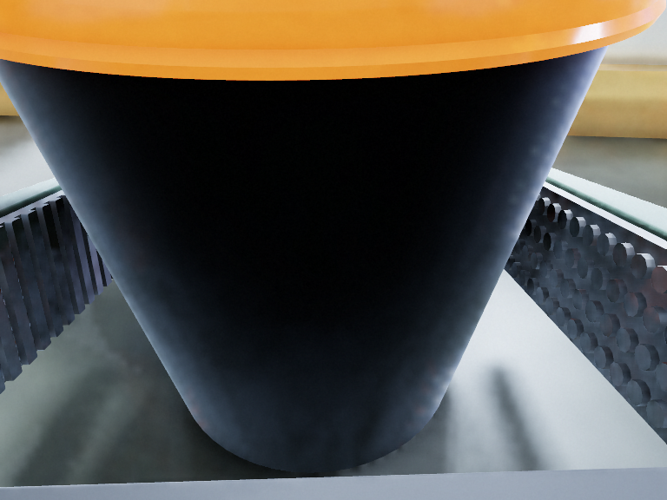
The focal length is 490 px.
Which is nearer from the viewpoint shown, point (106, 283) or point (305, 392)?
point (305, 392)

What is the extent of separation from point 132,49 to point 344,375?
5.0cm

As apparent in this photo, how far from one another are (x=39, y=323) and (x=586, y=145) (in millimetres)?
225

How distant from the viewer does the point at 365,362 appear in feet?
0.225

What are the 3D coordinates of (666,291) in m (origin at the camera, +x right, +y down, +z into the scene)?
(0.038, 0.005, 0.056)

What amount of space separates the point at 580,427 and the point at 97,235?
3.81 inches

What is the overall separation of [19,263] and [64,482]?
4.5cm

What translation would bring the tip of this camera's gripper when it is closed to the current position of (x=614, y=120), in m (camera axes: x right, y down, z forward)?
(0.135, -0.048, 0.104)

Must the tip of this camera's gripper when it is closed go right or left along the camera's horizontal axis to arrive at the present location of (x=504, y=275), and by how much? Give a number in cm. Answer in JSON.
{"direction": "right", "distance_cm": 5.6}

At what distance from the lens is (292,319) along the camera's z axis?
6.0 cm

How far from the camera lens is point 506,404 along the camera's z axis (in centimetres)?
10.6

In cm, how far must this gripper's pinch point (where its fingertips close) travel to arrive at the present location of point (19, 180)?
14.5

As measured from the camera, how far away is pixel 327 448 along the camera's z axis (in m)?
0.086

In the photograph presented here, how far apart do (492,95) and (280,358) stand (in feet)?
0.137

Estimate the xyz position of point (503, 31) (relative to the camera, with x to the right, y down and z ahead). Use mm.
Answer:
(13, -16, 37)

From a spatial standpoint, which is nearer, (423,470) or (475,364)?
(423,470)

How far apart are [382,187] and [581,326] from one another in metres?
0.047

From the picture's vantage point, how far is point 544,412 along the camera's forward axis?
104 mm

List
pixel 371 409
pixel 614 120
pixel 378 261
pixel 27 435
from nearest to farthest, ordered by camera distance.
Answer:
pixel 378 261 < pixel 371 409 < pixel 27 435 < pixel 614 120

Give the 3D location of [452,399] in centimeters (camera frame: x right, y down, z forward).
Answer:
(2.6, 3.3, 10.7)

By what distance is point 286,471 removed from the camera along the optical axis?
0.307 ft

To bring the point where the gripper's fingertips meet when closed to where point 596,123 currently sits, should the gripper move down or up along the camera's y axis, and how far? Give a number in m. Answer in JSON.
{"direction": "up", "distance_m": 0.047}

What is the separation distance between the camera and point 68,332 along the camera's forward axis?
0.126 m

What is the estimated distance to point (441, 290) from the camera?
2.50 inches

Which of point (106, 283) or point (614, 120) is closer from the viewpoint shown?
point (106, 283)

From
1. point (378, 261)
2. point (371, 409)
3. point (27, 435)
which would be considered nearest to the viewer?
point (378, 261)

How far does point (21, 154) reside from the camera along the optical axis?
0.733 feet
